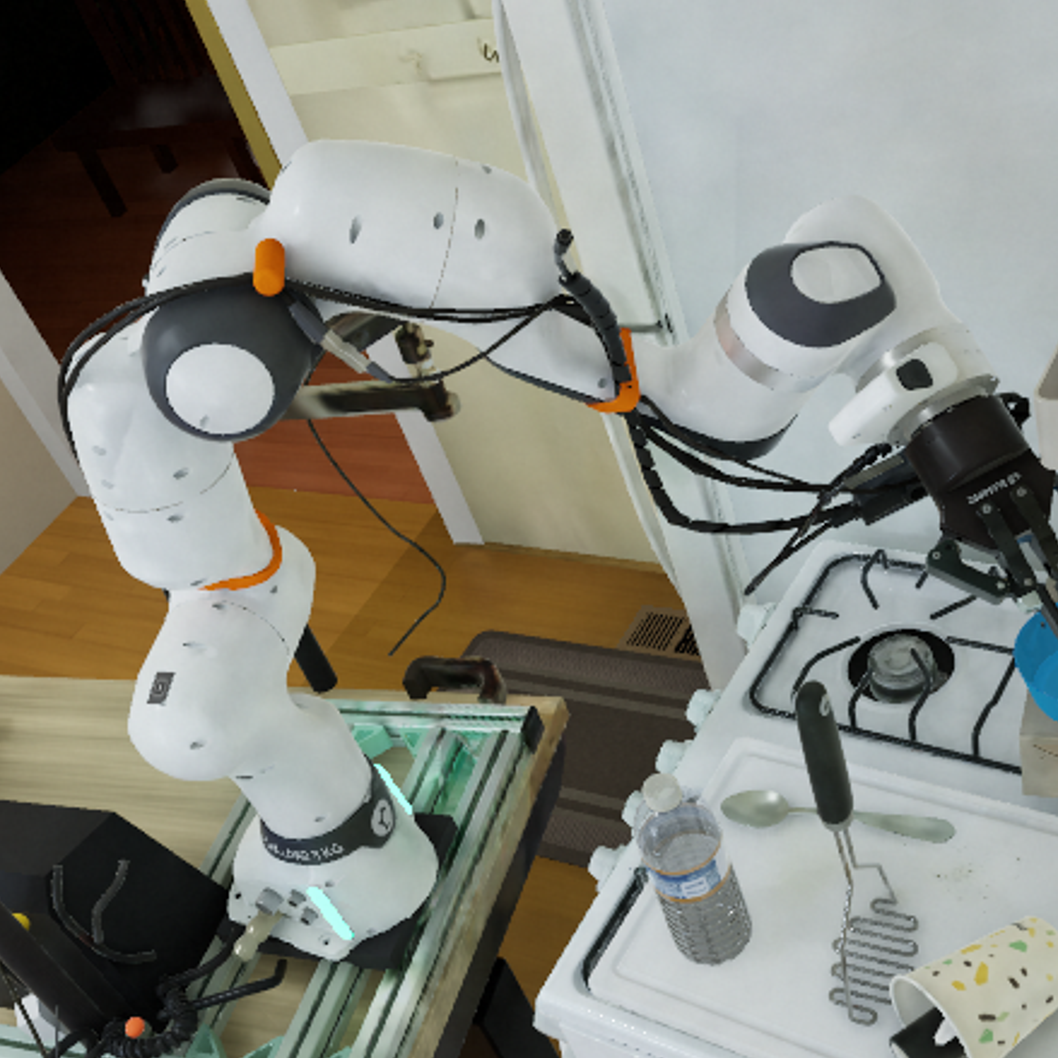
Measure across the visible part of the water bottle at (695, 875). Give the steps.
True span ≈ 6.2 cm
Edge pixels: (656, 890), (732, 863)
Span in pixels = √((732 − 656)² + (890 − 863)²) = 81 px
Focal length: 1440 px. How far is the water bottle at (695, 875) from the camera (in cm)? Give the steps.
Depth = focal length × true span ÷ span in pixels = 1440 × 6.2 ÷ 81 = 110.2 cm
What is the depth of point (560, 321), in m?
1.003
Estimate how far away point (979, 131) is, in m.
1.165
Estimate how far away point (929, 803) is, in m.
1.201
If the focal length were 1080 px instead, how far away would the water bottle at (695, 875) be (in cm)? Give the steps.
Depth = focal length × true span ÷ span in pixels = 1080 × 6.2 ÷ 81 = 82.7 cm
